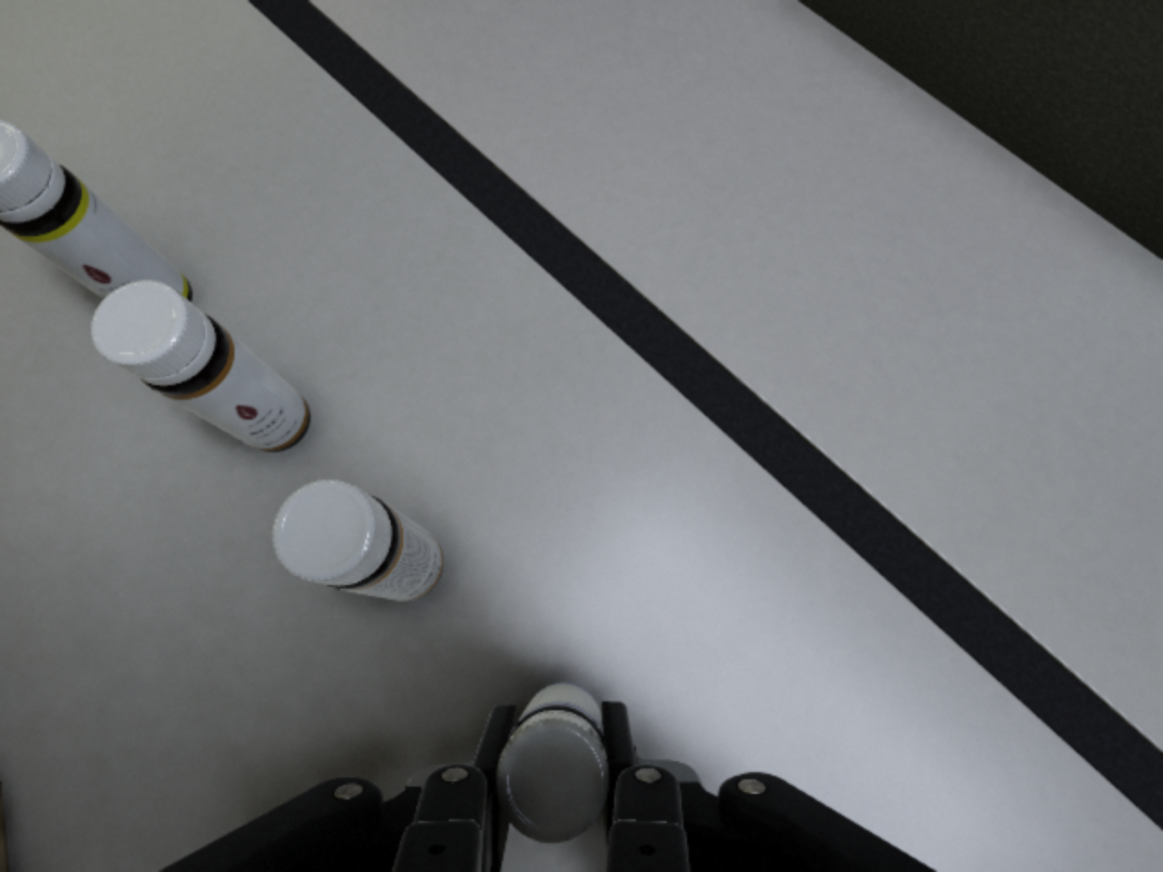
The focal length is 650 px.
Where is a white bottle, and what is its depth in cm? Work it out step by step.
Pixel: (91, 257)
Edges: (78, 280), (128, 225)
Span in the image = sqrt((128 - 78)^2 + (280 - 225)^2) = 74 px
Real span: about 2.3 cm
Distance from the camera = focal length * real span / span in the image = 650 * 2.3 / 74 = 20.2 cm
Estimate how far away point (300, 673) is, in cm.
20.8
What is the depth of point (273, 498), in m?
0.224
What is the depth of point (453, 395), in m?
0.236
